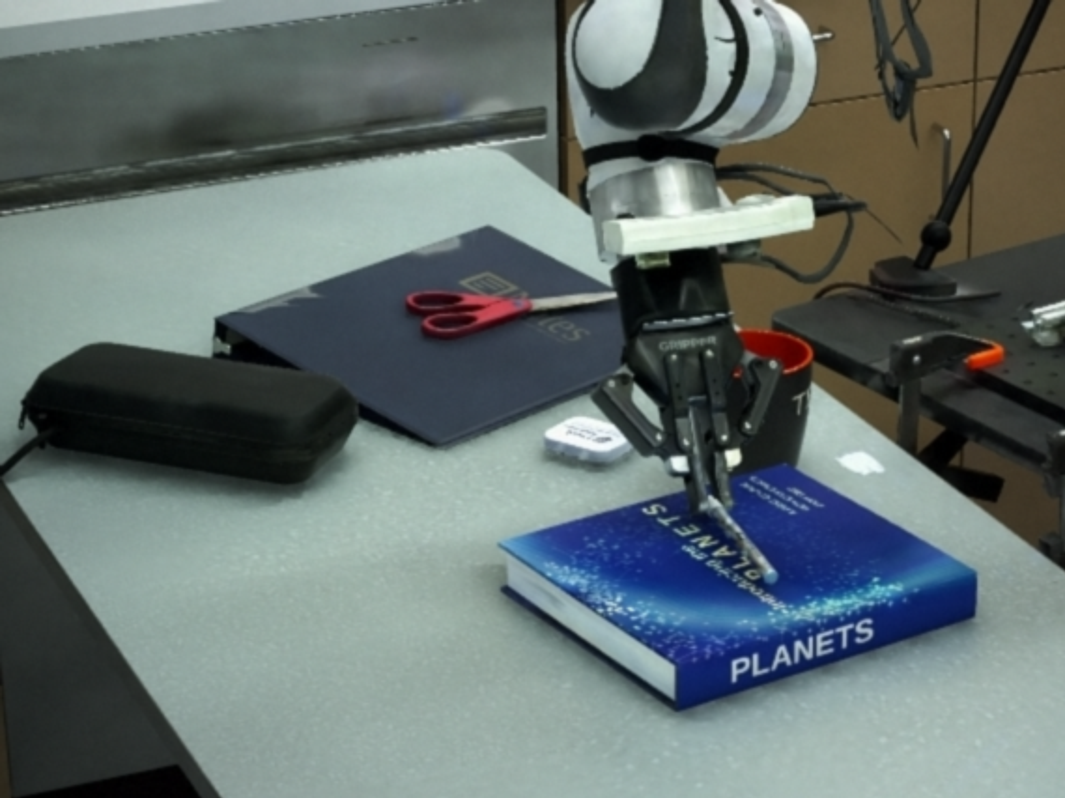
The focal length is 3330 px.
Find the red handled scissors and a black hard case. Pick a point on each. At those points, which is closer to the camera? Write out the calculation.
Red handled scissors: at (479, 309), depth ≈ 260.5 cm
Black hard case: at (217, 399), depth ≈ 236.5 cm
Depths: 236.5 < 260.5
Closer to the camera: black hard case
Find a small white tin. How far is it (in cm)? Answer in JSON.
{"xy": [567, 443], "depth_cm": 239.5}
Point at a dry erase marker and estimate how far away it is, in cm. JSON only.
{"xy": [725, 522], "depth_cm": 217.1}
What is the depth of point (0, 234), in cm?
285.9
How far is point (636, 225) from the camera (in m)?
2.129
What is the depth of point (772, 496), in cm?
225.5
